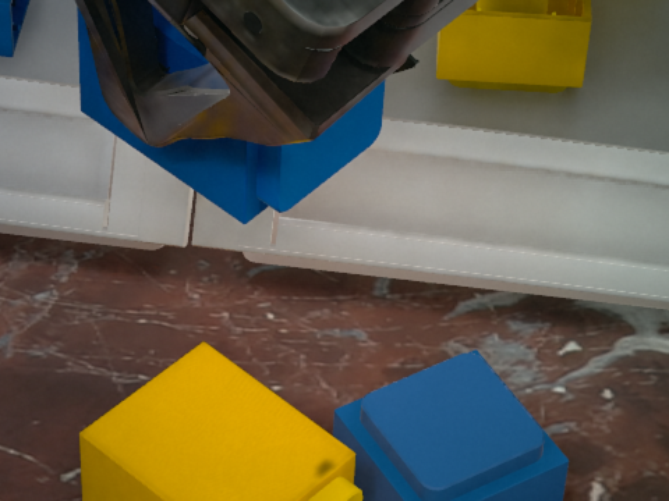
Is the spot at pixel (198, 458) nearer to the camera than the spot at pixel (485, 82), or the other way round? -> the spot at pixel (198, 458)
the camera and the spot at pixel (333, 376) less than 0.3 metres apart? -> no
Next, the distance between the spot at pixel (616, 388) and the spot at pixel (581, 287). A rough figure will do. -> 0.03 metres
